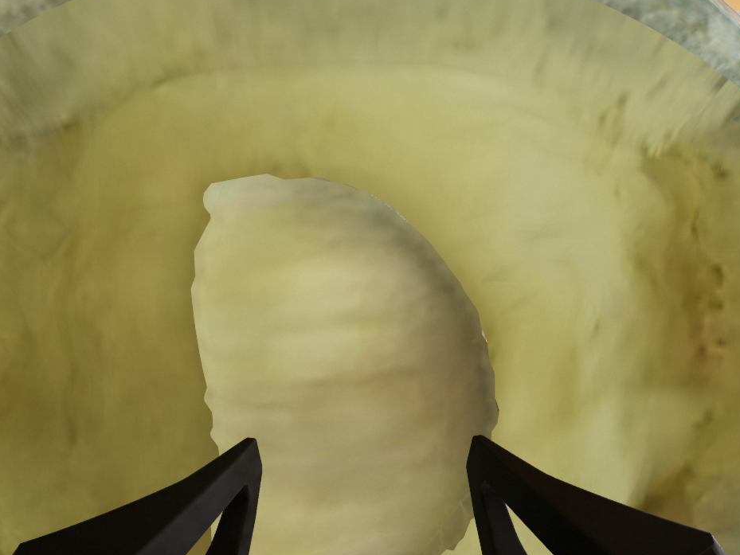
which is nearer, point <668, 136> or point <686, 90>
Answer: Point <686, 90>.
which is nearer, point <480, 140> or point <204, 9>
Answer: Point <204, 9>.
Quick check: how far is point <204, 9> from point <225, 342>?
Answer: 10.8 cm.
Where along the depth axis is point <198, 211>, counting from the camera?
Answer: 12.6 cm.
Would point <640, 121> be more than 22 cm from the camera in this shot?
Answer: No.
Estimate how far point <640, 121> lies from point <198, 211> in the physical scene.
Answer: 20.7 cm.
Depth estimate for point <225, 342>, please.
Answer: 11.2 cm.
